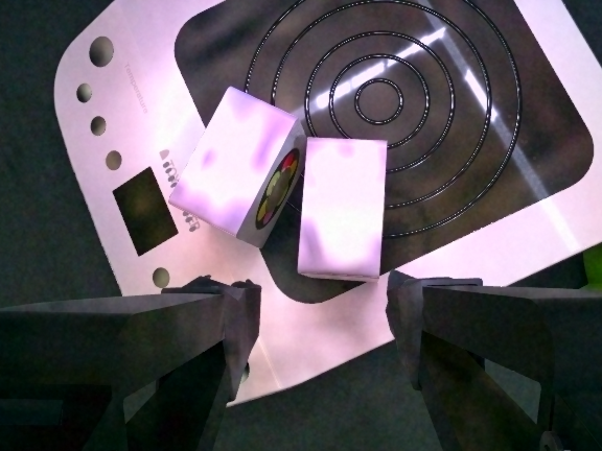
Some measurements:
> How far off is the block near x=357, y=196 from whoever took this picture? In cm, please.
14.6 cm
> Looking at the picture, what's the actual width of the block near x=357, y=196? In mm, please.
22 mm
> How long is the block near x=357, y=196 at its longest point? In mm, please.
38 mm
